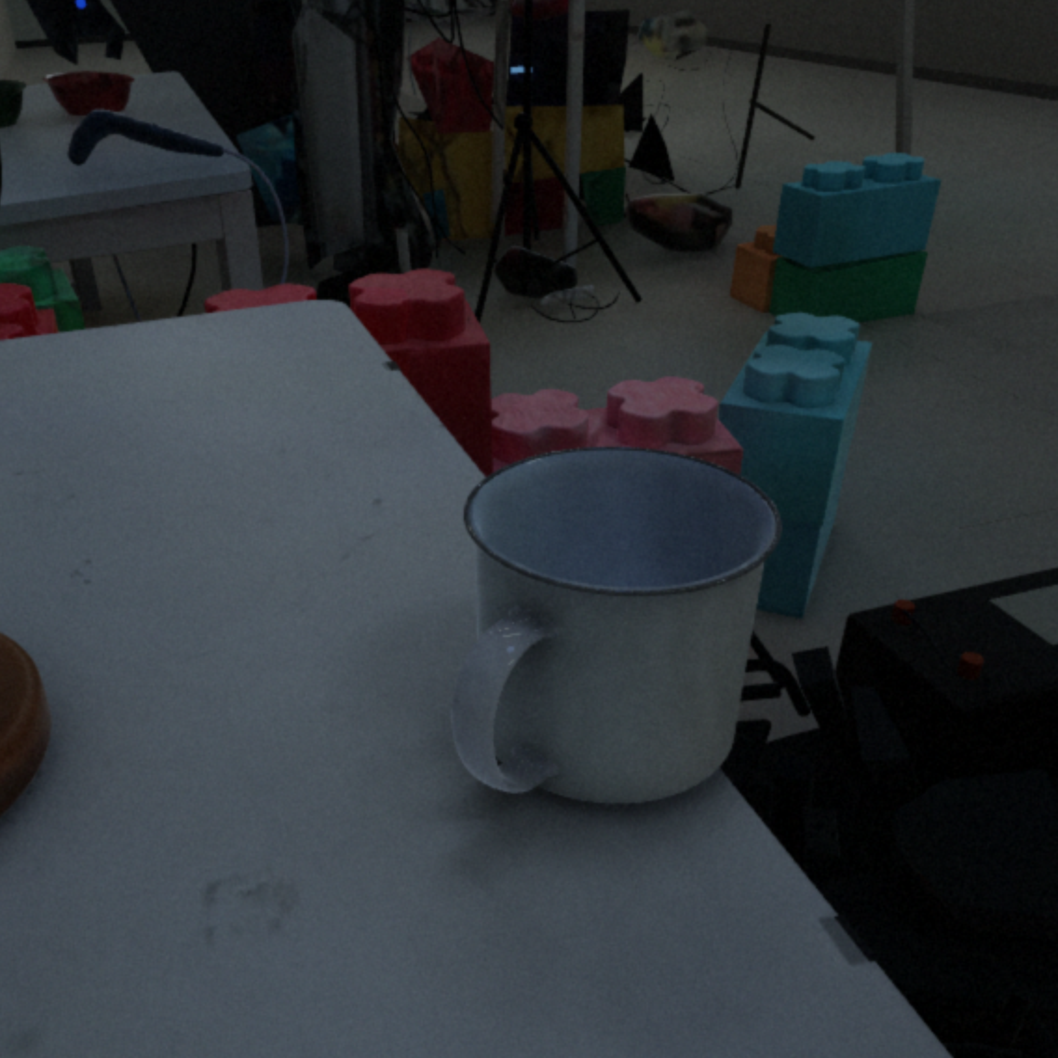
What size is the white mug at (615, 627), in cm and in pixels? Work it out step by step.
True size ~ 13.8 cm
Opposite edges: (605, 802), (627, 447)
Size in pixels = sqrt((627 - 605)**2 + (802 - 447)**2) = 356 px
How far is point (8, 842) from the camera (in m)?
0.373
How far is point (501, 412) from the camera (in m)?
1.167
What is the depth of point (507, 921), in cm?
33.5
